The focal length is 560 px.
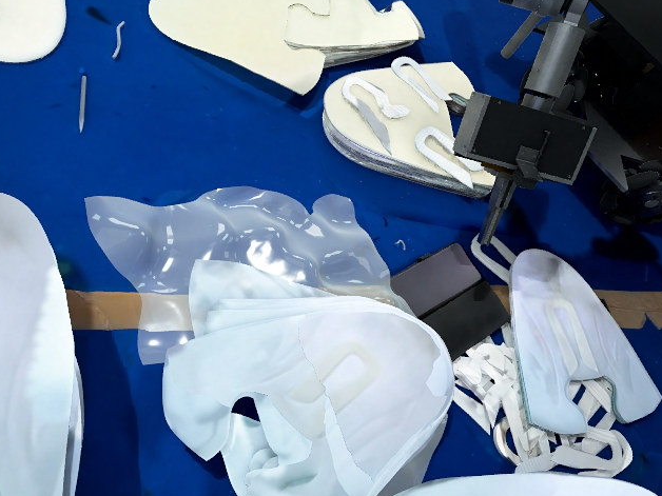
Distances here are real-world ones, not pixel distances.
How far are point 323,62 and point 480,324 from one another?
52.8cm

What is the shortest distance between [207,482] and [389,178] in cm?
57.3

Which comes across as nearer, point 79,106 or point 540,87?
point 540,87

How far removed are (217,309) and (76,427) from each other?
0.834ft

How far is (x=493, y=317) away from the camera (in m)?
0.903

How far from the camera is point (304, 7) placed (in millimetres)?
1037

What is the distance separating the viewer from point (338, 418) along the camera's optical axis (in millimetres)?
682

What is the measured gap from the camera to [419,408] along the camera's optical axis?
70.9cm

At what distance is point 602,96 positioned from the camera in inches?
42.11

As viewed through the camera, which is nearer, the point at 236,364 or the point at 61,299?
the point at 61,299

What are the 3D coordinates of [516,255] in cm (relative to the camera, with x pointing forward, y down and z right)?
(100.4, 1.3, 33.4)

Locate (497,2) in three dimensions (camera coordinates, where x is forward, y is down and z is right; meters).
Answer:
(1.339, -0.591, 0.400)

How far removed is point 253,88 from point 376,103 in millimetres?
219

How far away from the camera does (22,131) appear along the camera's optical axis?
2.630 feet

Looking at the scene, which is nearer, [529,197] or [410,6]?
[529,197]

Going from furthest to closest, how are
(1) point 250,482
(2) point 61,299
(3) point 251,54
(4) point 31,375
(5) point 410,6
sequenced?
1. (5) point 410,6
2. (3) point 251,54
3. (1) point 250,482
4. (2) point 61,299
5. (4) point 31,375

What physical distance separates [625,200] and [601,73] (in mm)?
263

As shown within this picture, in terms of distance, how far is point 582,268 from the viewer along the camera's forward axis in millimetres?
1043

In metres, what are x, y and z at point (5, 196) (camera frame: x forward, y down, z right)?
(0.547, -0.051, -0.320)

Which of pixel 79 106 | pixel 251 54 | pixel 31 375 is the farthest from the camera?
pixel 251 54

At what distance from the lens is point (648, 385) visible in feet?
3.123

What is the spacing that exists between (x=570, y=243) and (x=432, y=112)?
1.195 feet

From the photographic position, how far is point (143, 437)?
67.8 centimetres
